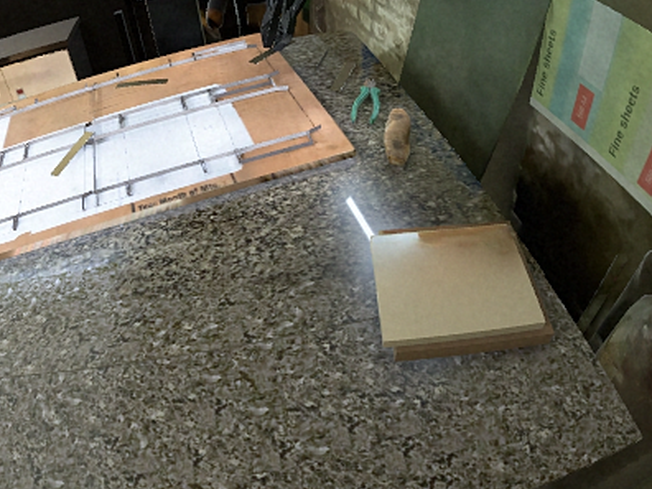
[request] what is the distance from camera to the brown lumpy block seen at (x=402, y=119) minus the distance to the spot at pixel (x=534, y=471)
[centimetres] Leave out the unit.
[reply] 40.3
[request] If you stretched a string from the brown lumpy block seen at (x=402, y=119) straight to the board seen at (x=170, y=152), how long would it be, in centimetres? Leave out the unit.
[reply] 43.2
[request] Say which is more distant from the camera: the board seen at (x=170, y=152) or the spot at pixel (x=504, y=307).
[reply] board seen at (x=170, y=152)
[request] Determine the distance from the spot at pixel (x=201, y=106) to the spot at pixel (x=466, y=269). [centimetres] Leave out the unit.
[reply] 63.1
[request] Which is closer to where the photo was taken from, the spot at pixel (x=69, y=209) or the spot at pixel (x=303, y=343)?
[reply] spot at pixel (x=303, y=343)
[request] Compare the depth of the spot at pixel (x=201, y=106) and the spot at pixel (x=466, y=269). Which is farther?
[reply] spot at pixel (x=201, y=106)
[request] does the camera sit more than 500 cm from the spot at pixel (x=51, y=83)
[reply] No.
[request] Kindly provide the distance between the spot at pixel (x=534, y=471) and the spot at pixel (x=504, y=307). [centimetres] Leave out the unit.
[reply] 20.5
